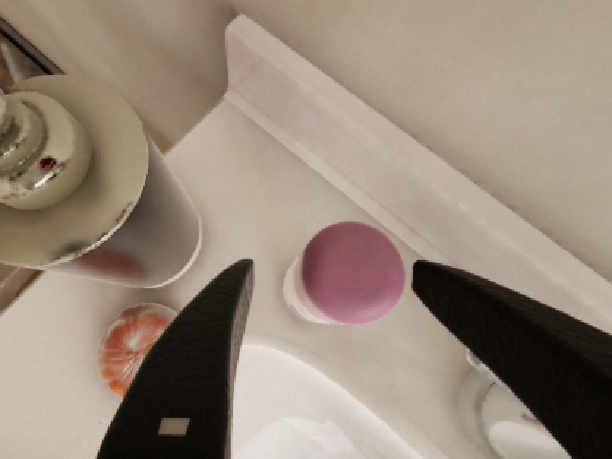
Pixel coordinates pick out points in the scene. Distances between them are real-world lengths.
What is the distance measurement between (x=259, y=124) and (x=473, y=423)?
21.2 centimetres

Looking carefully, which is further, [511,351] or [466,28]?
[466,28]

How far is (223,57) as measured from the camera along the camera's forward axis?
28.0cm

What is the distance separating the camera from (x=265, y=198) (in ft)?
0.855

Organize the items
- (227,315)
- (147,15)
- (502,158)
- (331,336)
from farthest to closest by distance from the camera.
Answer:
(147,15), (331,336), (502,158), (227,315)

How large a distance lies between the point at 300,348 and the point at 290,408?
0.109 meters

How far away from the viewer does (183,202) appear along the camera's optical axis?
0.186 meters

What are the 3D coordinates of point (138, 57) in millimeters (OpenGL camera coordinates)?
(-192, 198, -421)

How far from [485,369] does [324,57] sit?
0.516ft

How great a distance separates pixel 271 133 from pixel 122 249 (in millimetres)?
159

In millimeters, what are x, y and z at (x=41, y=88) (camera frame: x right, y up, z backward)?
(-89, 47, -120)

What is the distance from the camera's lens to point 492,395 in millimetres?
229

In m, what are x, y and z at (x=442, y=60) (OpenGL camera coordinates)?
(0.052, 0.067, -0.158)

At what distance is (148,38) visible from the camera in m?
0.350

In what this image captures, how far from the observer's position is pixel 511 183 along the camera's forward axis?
196 mm

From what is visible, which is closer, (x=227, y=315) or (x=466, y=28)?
(x=227, y=315)

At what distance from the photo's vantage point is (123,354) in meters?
0.211

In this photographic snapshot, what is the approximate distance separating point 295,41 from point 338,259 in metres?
0.132

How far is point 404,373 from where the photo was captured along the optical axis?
0.250m

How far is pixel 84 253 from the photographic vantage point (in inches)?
4.57

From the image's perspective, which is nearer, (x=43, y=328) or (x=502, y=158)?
(x=502, y=158)

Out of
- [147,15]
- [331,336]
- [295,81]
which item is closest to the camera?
[295,81]

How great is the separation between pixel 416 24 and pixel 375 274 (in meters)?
0.095
